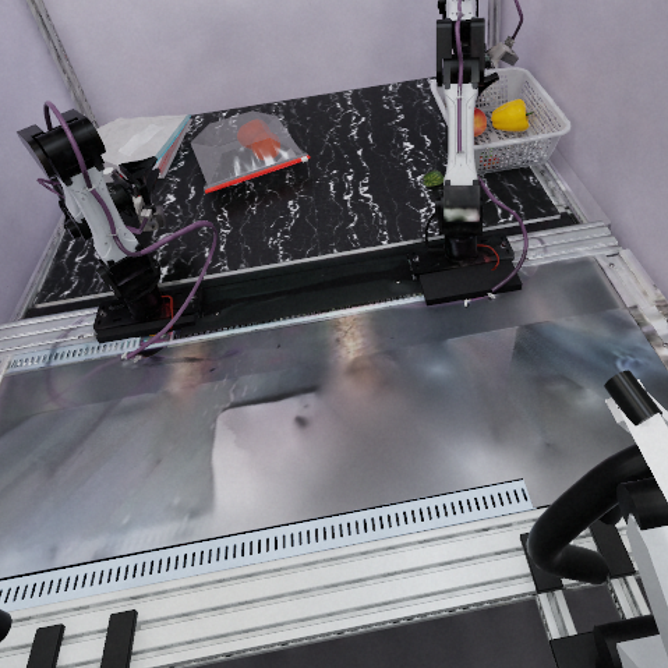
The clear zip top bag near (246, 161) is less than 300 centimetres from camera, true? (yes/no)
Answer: Yes.
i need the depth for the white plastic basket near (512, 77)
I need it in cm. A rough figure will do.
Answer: 140 centimetres.
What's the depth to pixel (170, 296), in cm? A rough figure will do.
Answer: Its depth is about 117 centimetres.
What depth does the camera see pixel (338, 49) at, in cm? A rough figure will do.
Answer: Its depth is about 156 centimetres.
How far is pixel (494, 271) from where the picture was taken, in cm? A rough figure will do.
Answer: Approximately 109 centimetres.
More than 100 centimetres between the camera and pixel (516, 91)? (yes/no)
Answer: Yes.
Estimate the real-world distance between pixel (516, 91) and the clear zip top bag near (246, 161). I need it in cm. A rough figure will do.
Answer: Close to 74 centimetres.
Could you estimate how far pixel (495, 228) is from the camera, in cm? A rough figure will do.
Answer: 119 centimetres, roughly.
